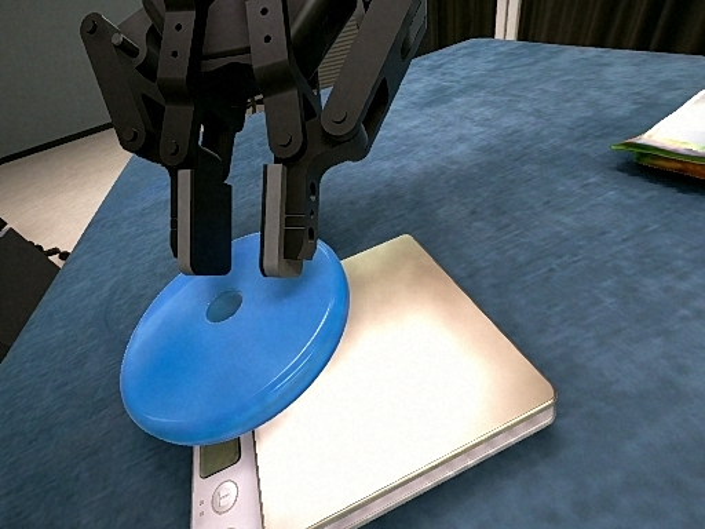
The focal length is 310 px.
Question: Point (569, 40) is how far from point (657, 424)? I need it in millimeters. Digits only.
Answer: 671

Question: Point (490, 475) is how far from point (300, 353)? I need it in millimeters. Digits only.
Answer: 74

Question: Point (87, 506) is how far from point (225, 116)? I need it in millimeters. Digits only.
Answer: 162

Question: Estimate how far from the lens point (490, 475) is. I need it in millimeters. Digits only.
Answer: 100

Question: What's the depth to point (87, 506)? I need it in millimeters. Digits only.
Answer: 120

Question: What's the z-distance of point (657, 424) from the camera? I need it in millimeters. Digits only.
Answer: 100

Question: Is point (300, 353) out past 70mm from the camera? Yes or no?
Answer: yes

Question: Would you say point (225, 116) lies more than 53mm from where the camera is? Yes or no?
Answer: yes

